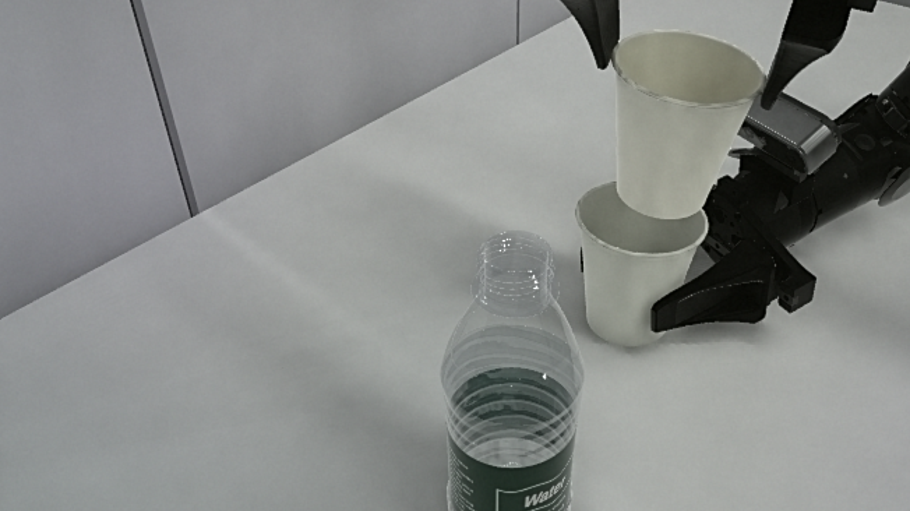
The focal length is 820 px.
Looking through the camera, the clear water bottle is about 14 in away.
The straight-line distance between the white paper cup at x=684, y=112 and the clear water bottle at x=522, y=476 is 7 in.
